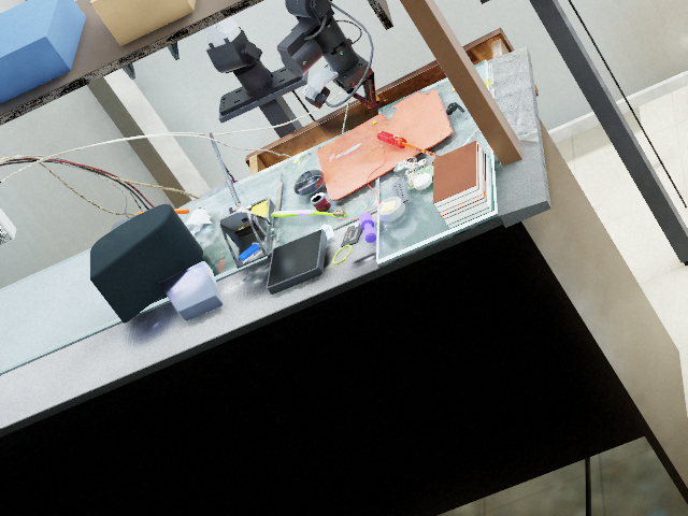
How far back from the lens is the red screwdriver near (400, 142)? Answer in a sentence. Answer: I'd estimate 4.38 m.
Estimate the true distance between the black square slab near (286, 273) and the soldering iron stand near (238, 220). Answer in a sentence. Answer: That's roughly 0.19 m.
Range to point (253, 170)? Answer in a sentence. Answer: Its depth is about 4.77 m.
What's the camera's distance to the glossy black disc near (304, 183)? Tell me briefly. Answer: Around 4.44 m.
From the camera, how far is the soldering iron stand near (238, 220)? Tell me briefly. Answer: Roughly 4.39 m from the viewpoint.
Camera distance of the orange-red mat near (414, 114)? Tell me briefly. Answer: Close to 4.47 m.
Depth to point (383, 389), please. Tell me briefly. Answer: 4.34 m, roughly.
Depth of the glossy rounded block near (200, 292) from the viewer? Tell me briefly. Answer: Estimated at 4.35 m.
